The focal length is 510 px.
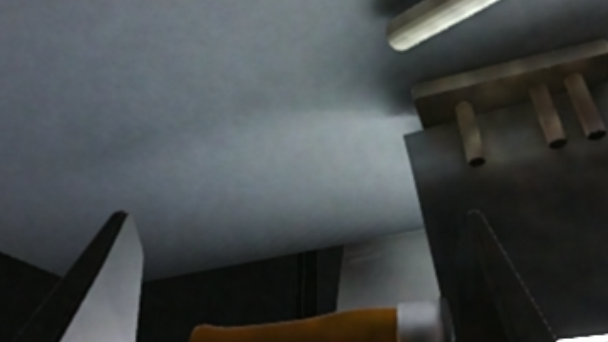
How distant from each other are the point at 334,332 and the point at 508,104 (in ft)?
0.522

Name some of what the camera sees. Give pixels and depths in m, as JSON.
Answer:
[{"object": "wooden peg stand", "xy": [483, 95], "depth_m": 0.281}]

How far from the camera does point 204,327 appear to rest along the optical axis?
12.15 inches

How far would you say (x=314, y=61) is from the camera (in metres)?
0.277

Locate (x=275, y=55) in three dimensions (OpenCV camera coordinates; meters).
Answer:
(-0.015, -0.064, 0.273)

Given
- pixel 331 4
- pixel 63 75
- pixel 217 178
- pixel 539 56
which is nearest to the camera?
pixel 331 4

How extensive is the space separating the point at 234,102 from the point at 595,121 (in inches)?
7.86

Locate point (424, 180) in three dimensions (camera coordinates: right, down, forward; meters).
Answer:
(0.070, 0.004, 0.290)

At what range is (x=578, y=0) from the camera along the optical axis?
9.20 inches

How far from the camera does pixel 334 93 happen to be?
300 millimetres

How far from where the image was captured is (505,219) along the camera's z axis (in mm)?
257

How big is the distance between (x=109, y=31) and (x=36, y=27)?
0.118 ft

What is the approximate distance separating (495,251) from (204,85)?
0.242 m

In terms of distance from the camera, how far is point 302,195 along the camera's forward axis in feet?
1.342

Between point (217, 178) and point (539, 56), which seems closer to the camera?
point (539, 56)

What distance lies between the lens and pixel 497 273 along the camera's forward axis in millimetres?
78

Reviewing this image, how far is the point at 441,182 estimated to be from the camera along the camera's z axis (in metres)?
0.284

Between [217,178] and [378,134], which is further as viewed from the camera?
[217,178]
